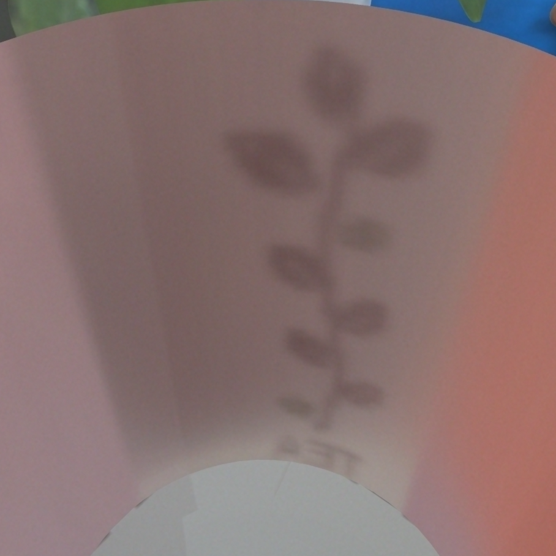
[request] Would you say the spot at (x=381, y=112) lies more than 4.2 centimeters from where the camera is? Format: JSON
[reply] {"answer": true}
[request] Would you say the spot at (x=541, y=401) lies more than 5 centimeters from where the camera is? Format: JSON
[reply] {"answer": true}
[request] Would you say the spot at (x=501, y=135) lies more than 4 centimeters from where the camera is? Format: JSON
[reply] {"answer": true}
